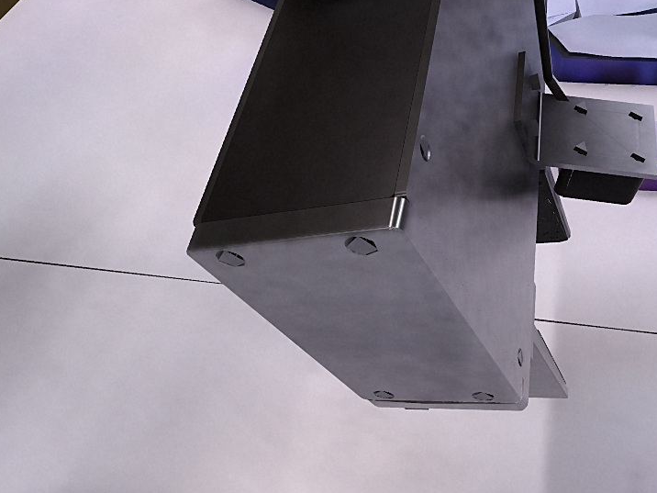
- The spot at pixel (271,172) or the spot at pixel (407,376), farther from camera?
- The spot at pixel (407,376)
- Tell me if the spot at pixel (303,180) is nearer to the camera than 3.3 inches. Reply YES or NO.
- NO
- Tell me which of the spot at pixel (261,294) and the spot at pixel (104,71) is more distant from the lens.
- The spot at pixel (104,71)
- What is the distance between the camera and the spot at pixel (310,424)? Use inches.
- About 12.5 inches
